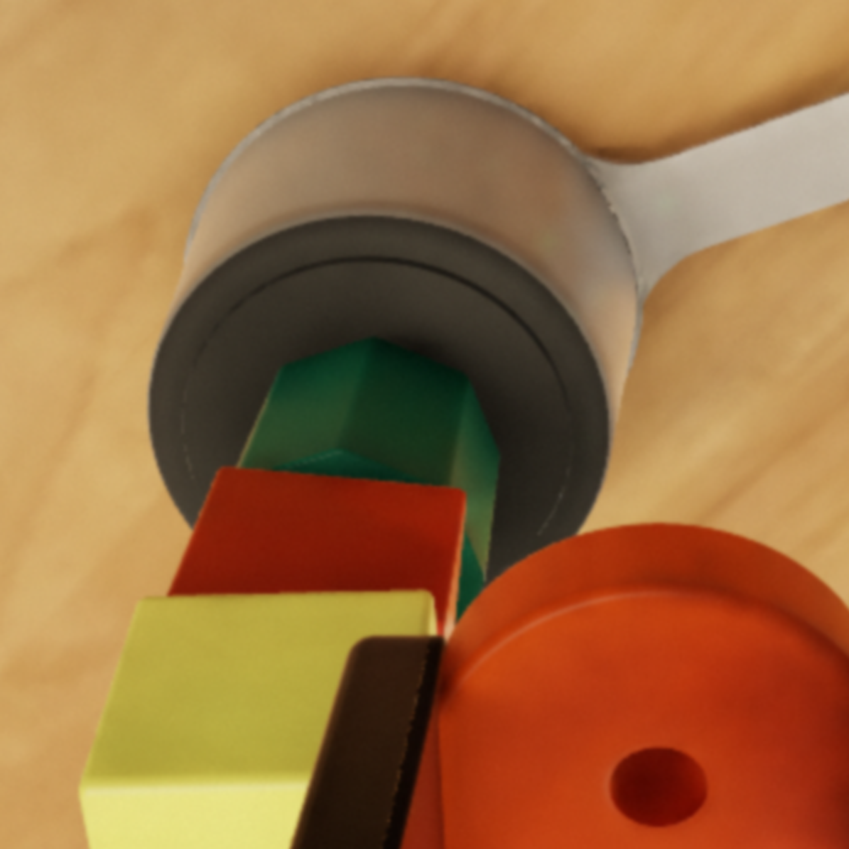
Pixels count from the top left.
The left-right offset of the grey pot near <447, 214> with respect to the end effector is 3 centimetres left.
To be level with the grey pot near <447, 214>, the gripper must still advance 14 centimetres.
